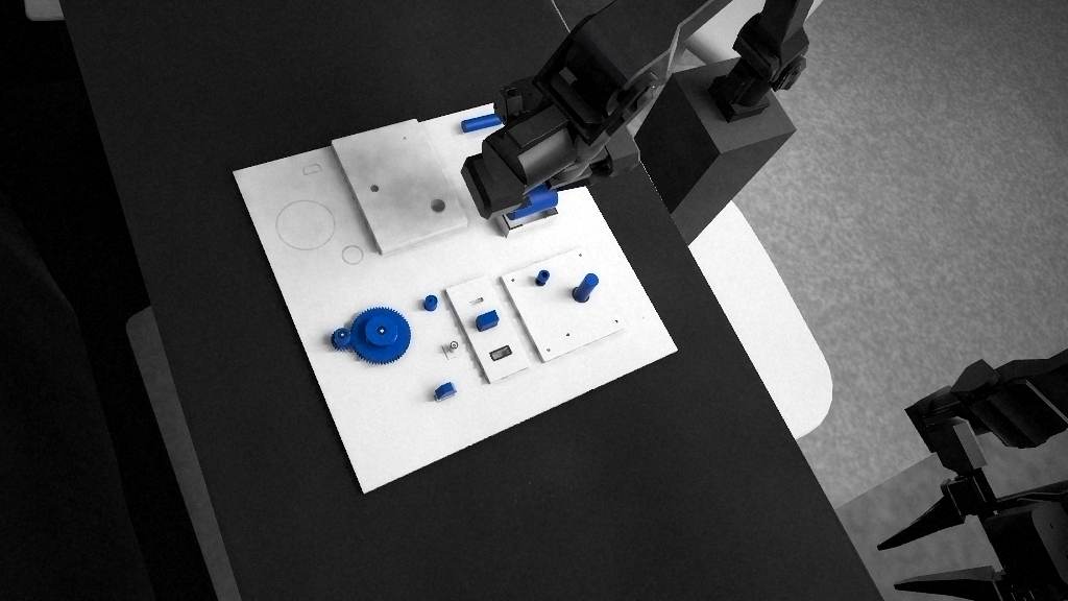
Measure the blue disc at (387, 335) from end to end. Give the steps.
True size ≈ 5.8 cm
Edges: (353, 335), (410, 335)
Apparent size = 410 - 353 = 57 px
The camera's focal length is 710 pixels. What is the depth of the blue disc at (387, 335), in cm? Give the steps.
Distance from the camera = focal length · true size / apparent size = 710 · 5.8 / 57 = 72.2 cm
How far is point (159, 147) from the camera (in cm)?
77.9
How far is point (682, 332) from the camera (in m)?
0.840
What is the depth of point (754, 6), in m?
1.696
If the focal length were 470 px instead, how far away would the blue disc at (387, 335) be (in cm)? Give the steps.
Distance from the camera = focal length · true size / apparent size = 470 · 5.8 / 57 = 47.8 cm
